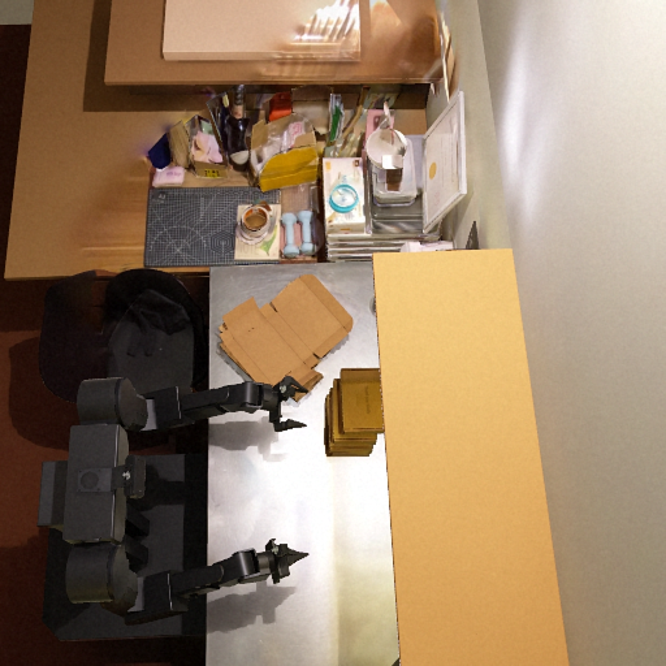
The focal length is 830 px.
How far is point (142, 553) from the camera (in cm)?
274.2
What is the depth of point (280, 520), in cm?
239.8
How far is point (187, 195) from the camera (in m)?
2.871
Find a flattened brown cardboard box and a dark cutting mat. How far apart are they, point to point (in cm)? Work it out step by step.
Flattened brown cardboard box: pixel (302, 332), depth: about 257.3 cm
Dark cutting mat: pixel (197, 236), depth: about 281.5 cm
Difference across the image: about 48.8 cm
Depth difference = 281.5 - 257.3 = 24.2 cm
Total distance = sqrt(difference across the image^2 + depth difference^2) = sqrt(48.8^2 + 24.2^2) = 54.5 cm
